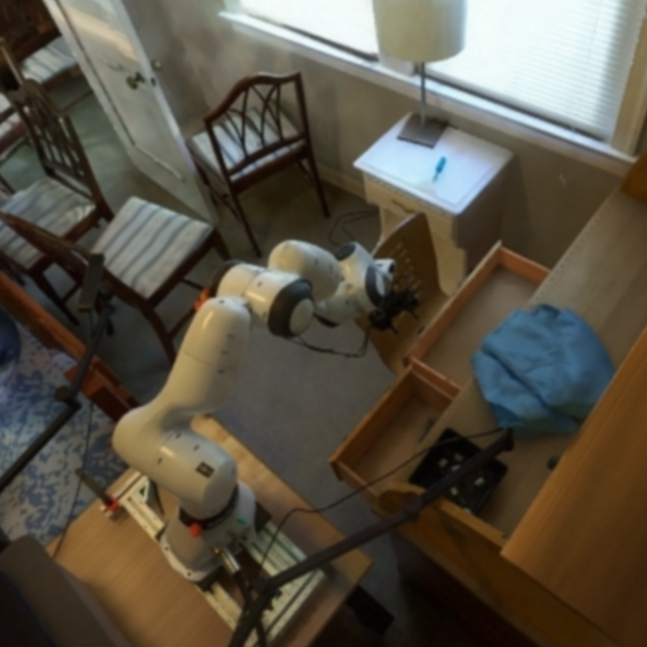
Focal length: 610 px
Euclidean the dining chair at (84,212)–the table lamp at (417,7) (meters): 1.7
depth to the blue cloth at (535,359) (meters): 1.6
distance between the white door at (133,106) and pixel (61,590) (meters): 2.2
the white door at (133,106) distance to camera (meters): 2.8
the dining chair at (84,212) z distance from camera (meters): 2.7
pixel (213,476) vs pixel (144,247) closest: pixel (213,476)
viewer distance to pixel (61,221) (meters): 2.7
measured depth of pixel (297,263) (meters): 1.2
